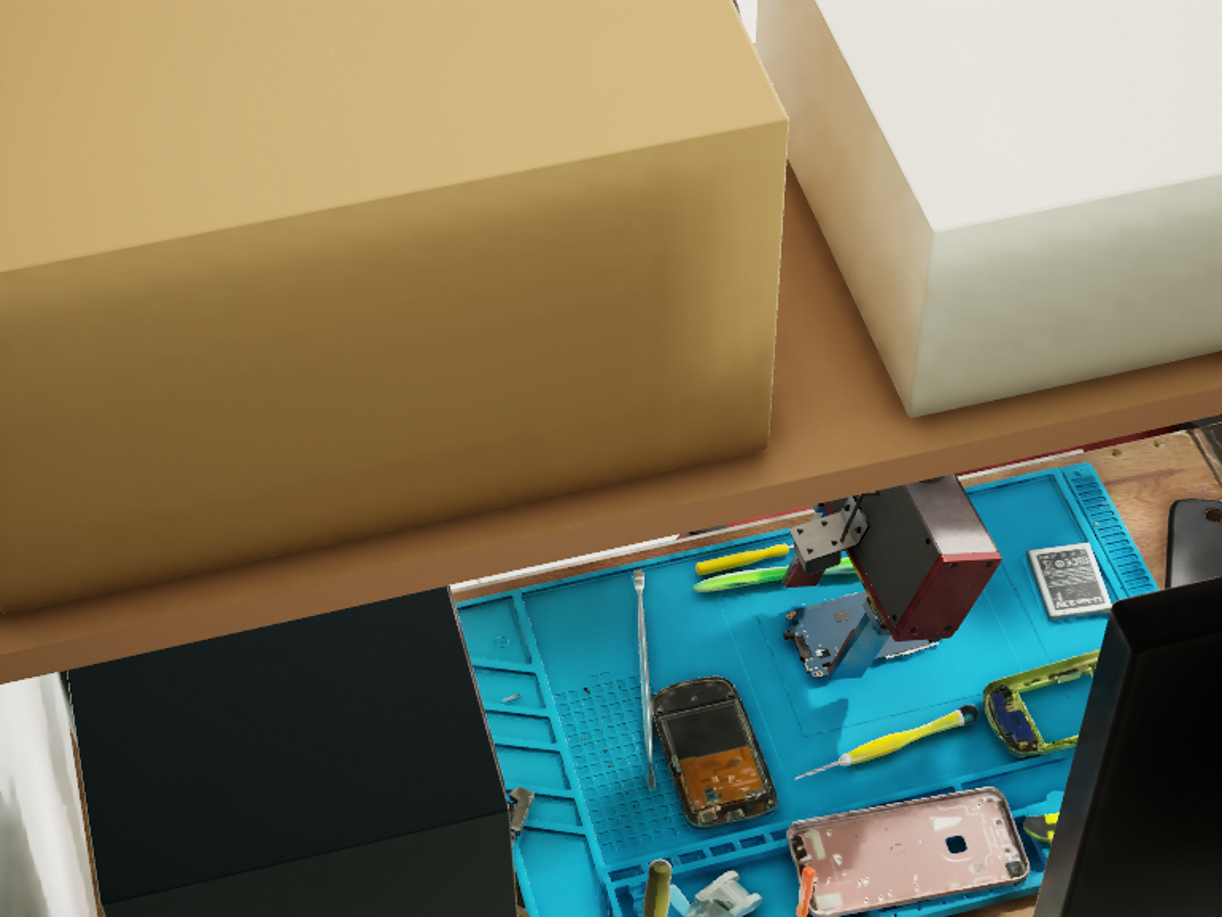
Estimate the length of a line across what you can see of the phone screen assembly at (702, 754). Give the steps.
True span ≈ 5.9 cm
Endpoints: (668, 766), (755, 737)
Span in the image = √((755 - 668)² + (766 - 737)²) = 92 px
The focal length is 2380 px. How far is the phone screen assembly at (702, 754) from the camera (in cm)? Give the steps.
Distance = focal length × true span / span in the image = 2380 × 5.9 / 92 = 152.6 cm
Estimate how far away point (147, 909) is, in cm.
104.3
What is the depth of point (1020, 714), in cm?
151.2
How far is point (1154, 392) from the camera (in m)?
0.827
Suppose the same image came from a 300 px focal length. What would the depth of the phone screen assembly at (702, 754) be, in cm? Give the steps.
Distance = focal length × true span / span in the image = 300 × 5.9 / 92 = 19.2 cm
